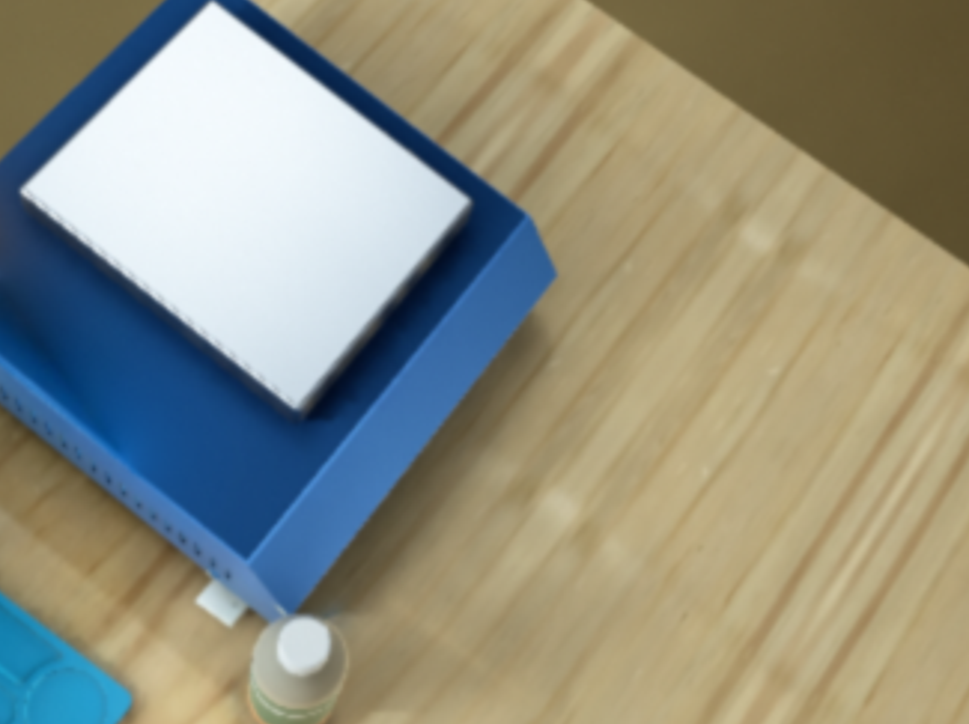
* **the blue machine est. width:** 10.5 inches.
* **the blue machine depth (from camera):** 31.5 inches.
